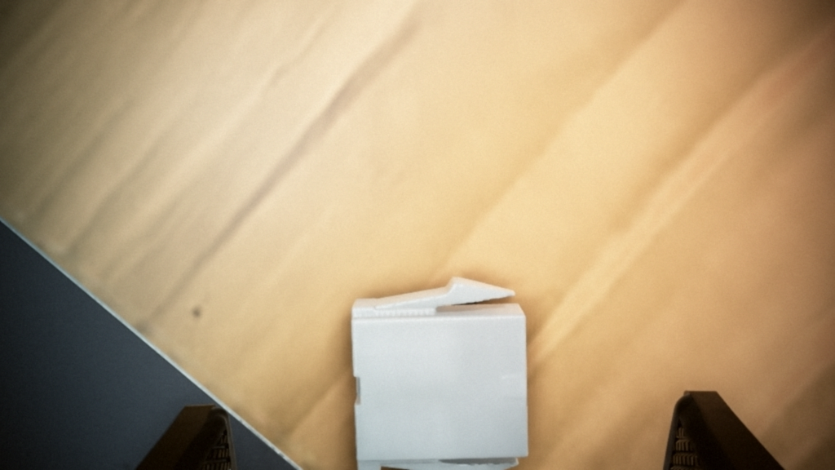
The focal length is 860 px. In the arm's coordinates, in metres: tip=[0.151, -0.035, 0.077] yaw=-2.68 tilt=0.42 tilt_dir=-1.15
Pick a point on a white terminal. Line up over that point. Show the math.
White terminal: pixel (443, 403)
Spot straight below the gripper: (448, 423)
Gap right in the picture ≈ -0.001 m
Gap up in the picture ≈ 0.004 m
Picture right, in the arm's axes = (cos(yaw), sin(yaw)) = (cos(-2.68), sin(-2.68)) = (-0.895, -0.445)
Picture up, in the arm's axes = (-sin(yaw), cos(yaw)) = (0.445, -0.895)
Move = gap right · picture right + gap up · picture up = -0.001 · (-0.895, -0.445) + 0.004 · (0.445, -0.895) = (0.003, -0.003) m
Target = tip + move = (0.151, -0.035) + (0.003, -0.003) = (0.154, -0.038) m
Distance to move = √(0.003² + (-0.003)²) = 0.004 m
Lined up already (within 0.02 m)? 0.004 < 0.02, so yes
